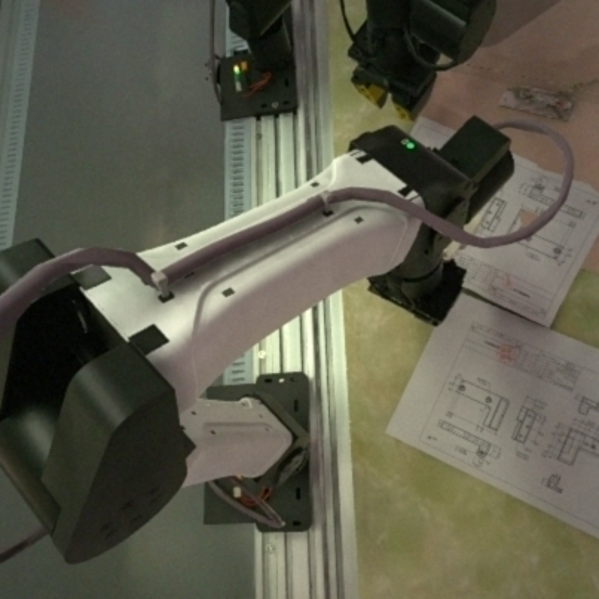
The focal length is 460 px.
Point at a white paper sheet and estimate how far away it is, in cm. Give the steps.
Location: (523, 431)
Endpoints: (502, 490), (566, 335)
Span in the image = sqrt((566 - 502)^2 + (490 - 335)^2) = 168 px
Actual span: about 20.9 cm
Depth = focal length * actual span / span in the image = 460 * 20.9 / 168 = 57.2 cm
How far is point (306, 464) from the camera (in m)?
0.576
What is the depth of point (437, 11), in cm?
40.4
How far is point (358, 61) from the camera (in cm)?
52.5
